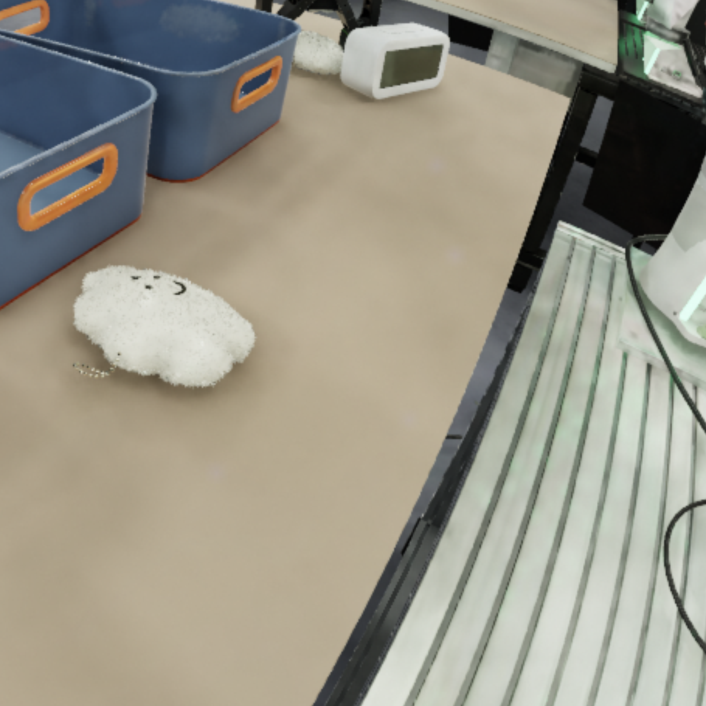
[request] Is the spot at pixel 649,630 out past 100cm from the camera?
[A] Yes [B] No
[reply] B
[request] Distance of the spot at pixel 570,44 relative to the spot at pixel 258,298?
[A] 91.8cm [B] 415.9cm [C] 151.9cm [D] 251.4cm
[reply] C
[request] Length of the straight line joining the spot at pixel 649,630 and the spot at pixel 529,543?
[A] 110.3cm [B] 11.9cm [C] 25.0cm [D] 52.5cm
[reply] B
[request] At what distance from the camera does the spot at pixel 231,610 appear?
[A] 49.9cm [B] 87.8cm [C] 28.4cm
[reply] C
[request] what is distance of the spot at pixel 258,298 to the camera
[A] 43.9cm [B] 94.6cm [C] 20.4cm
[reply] A
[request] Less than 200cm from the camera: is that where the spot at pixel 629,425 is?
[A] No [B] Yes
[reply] B
